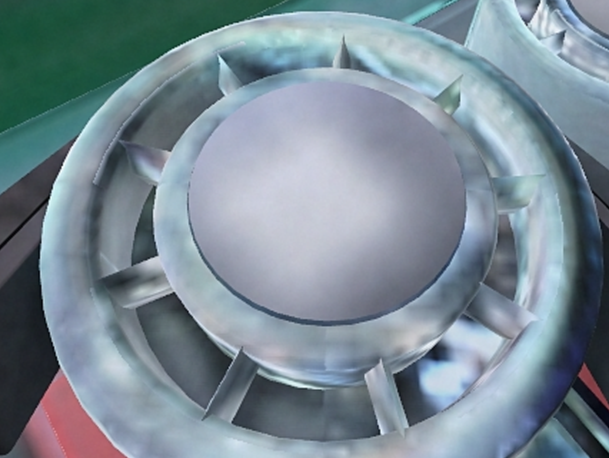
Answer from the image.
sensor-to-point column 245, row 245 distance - 2 inches
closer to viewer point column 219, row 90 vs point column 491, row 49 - point column 219, row 90
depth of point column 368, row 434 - 2 inches
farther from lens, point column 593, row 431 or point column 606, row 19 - point column 606, row 19
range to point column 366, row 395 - 2 inches
